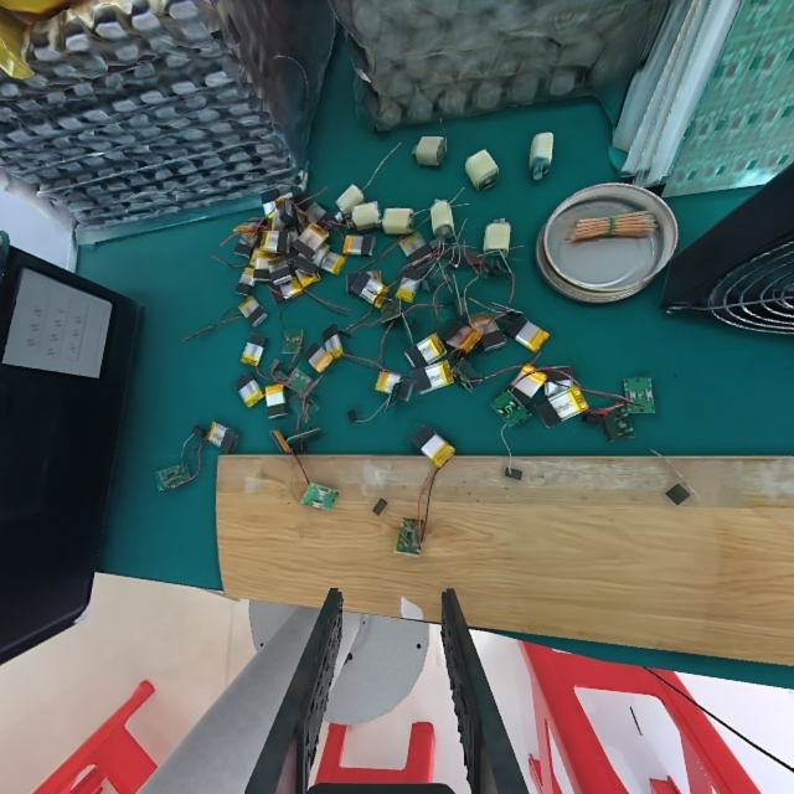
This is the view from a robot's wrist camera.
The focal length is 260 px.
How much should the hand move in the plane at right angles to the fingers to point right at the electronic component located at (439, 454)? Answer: right: 0.036 m, up: 0.061 m
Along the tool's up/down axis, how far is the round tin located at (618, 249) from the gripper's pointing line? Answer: up: 0.222 m
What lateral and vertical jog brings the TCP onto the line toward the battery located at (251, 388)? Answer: left: 0.139 m, up: 0.114 m
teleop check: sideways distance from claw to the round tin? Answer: right: 0.177 m
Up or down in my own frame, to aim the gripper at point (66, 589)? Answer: down
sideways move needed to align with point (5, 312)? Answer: left: 0.300 m
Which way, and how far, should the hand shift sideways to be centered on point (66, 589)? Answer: left: 0.298 m
